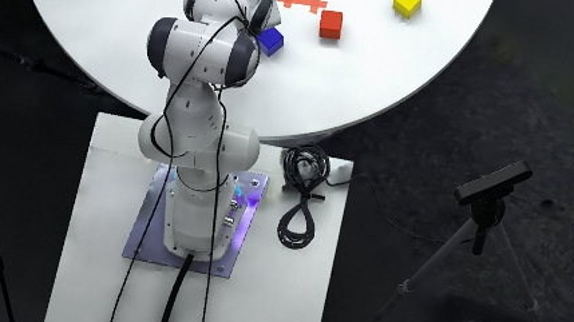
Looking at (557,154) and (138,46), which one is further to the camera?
(557,154)

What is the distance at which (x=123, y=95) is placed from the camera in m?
4.581

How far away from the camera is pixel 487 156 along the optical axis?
17.381 feet

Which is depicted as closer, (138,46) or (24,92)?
(138,46)

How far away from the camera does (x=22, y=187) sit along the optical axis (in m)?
5.285

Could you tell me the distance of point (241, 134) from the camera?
4108mm

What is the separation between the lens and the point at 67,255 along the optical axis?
445.7cm

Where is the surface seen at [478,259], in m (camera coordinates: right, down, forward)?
(0.506, 0.262, 5.197)

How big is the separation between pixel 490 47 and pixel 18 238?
138.4 cm

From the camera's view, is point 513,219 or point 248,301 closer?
point 248,301

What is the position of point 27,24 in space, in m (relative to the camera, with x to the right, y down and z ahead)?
(-0.715, -0.376, 5.451)

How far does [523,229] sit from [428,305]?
0.332 m

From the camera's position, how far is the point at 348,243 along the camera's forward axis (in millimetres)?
5218

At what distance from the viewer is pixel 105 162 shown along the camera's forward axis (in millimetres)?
4533

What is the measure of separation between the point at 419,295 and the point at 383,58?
82.6cm

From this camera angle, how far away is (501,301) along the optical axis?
5.157 metres

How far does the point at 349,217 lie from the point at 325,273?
82.3 centimetres
